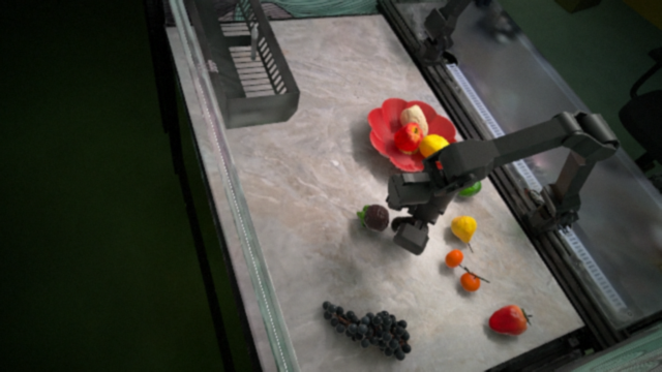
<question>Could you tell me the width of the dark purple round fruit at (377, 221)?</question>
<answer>My estimate is 6.4 centimeters.</answer>
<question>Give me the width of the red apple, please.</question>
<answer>The red apple: about 7.6 centimeters.</answer>
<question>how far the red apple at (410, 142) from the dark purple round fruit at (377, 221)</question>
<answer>Roughly 25.7 centimeters in a straight line.</answer>
